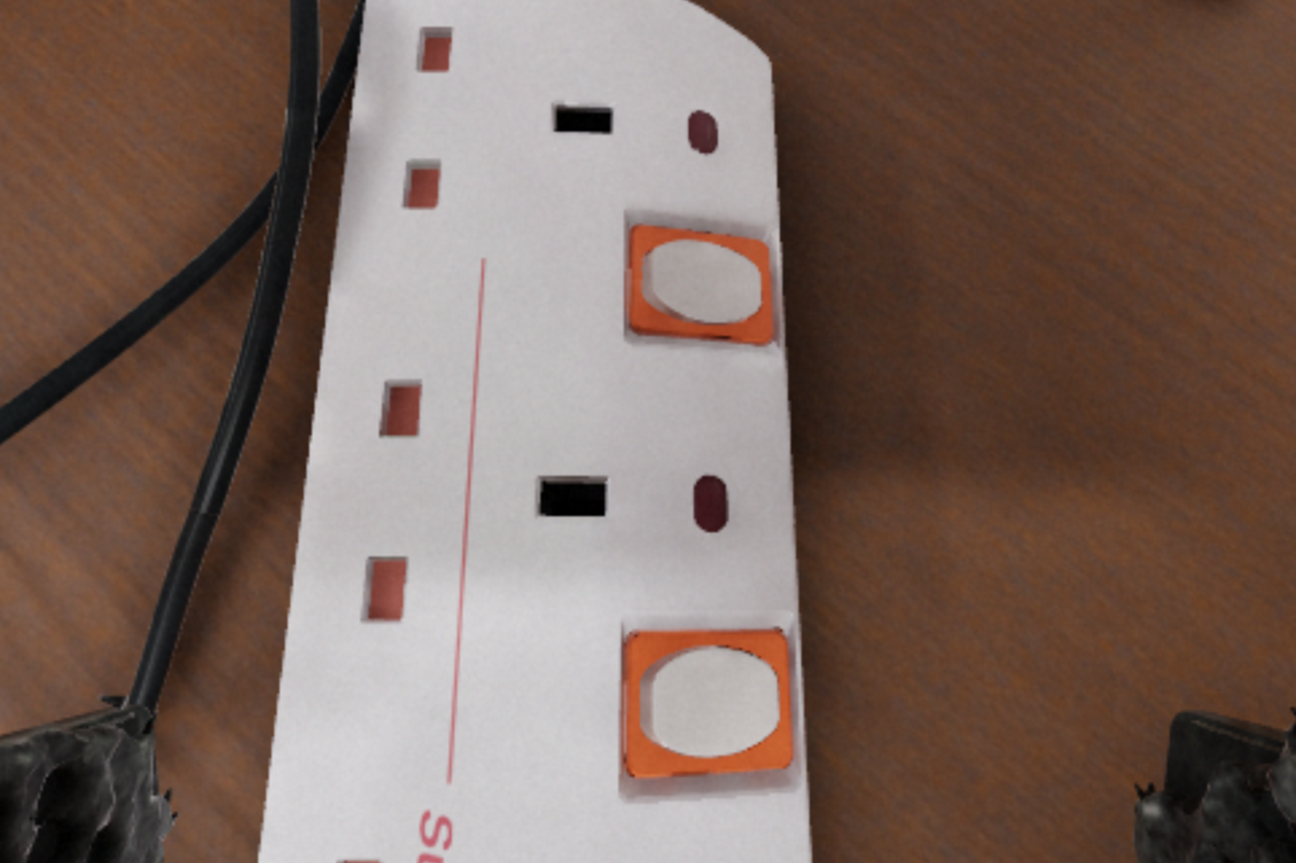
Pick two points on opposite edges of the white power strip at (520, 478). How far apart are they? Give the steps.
Actual span ≈ 6.3 cm
Endpoints: (306, 478), (793, 478)
Span in the image = 793 - 306 = 487 px
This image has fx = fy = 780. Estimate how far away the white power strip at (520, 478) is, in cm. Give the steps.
Depth = focal length * actual span / span in the image = 780 * 6.3 / 487 = 10.1 cm
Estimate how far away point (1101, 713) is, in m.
0.120
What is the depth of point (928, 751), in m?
0.117
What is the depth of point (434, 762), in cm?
8.9
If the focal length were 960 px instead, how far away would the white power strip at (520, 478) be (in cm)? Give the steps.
Depth = focal length * actual span / span in the image = 960 * 6.3 / 487 = 12.4 cm
